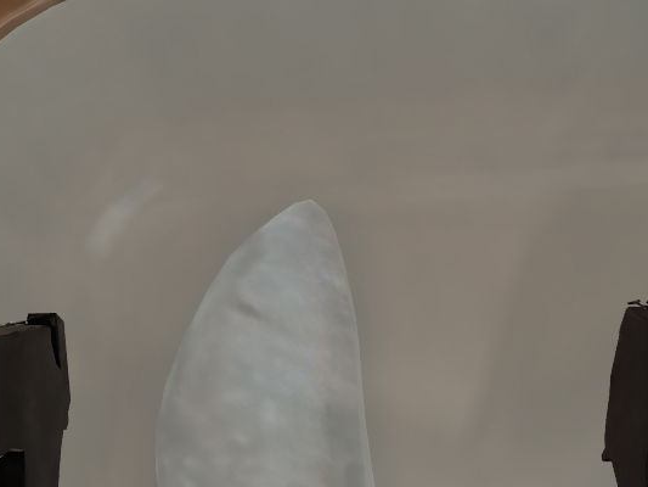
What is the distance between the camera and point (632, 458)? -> Close to 7.6 centimeters.
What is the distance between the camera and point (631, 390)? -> Close to 7.6 centimeters.
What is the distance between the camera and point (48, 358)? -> Close to 7.8 centimeters.
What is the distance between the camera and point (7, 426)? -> Close to 6.8 centimeters.
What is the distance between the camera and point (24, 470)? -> Close to 7.2 centimeters.
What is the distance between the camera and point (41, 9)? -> Close to 17.6 centimeters.
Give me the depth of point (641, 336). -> It's 7.4 centimeters away.
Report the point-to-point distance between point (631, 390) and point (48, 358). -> It comes to 5.0 centimeters.
